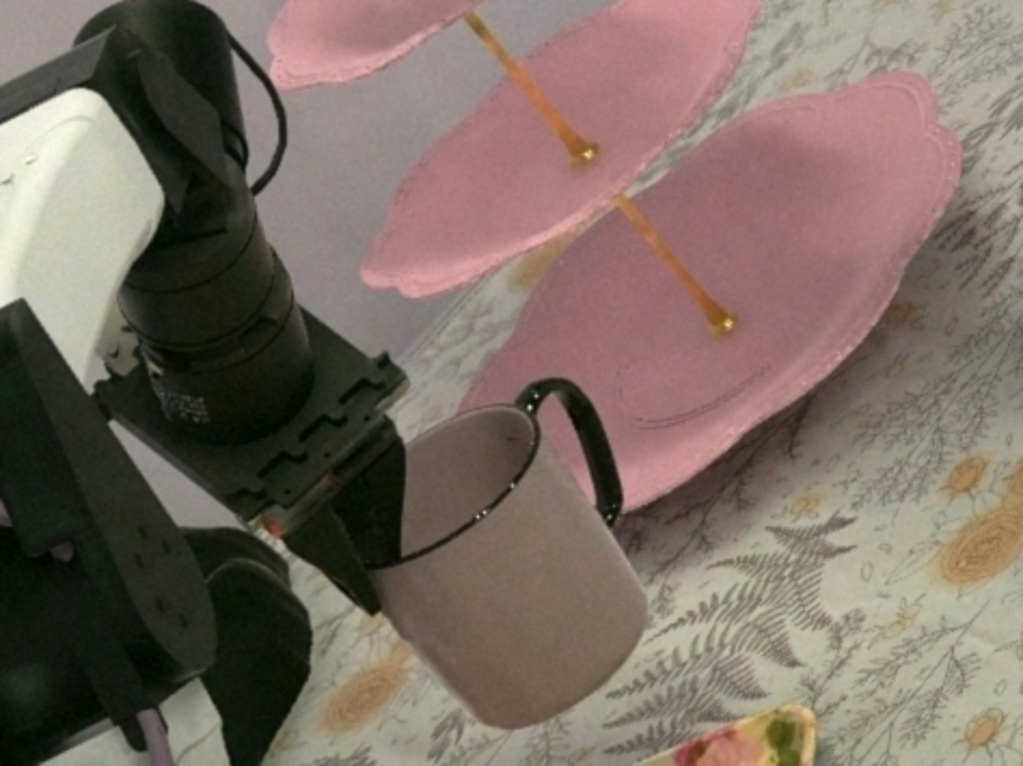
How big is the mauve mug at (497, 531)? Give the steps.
Real span ≈ 12.1 cm
Opposite edges: (447, 418), (575, 705)
Apparent span = √((575 − 447)² + (705 − 418)²) = 314 px
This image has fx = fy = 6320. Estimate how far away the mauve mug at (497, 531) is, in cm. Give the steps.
Distance from the camera = focal length × real span / apparent span = 6320 × 12.1 / 314 = 243.5 cm
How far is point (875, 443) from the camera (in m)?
2.520
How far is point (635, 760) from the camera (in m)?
2.434
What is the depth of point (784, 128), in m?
2.686
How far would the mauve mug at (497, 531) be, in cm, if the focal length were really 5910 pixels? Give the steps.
Distance from the camera = focal length × real span / apparent span = 5910 × 12.1 / 314 = 227.7 cm
